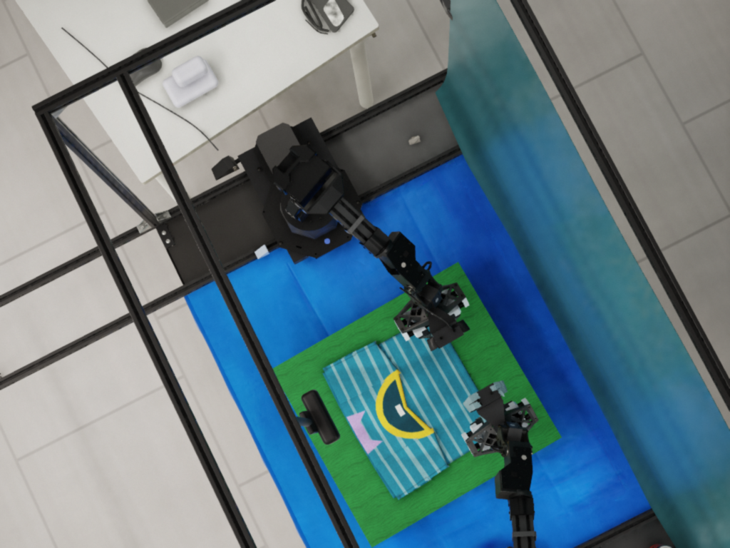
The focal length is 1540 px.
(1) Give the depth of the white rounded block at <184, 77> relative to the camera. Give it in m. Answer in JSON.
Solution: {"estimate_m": 3.41}
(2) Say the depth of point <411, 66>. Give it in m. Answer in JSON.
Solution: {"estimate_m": 4.20}
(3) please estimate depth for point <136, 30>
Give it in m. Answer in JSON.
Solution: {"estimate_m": 3.50}
